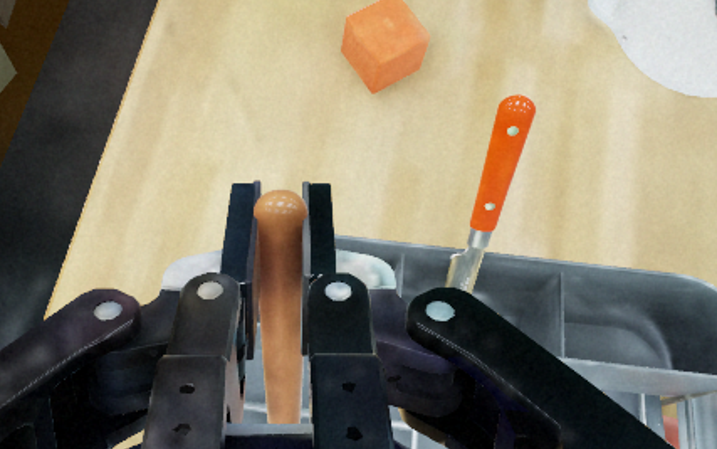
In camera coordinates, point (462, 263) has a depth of 18.1 inches.
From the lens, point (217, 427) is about 4.5 inches away.
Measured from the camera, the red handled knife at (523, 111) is 15.0 inches away.
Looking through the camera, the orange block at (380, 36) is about 24.5 inches away.
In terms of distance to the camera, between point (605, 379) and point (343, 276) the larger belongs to point (605, 379).
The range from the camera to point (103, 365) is 5.6 inches.
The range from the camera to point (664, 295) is 19.2 inches.
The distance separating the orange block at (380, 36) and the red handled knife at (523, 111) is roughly 10.5 inches.
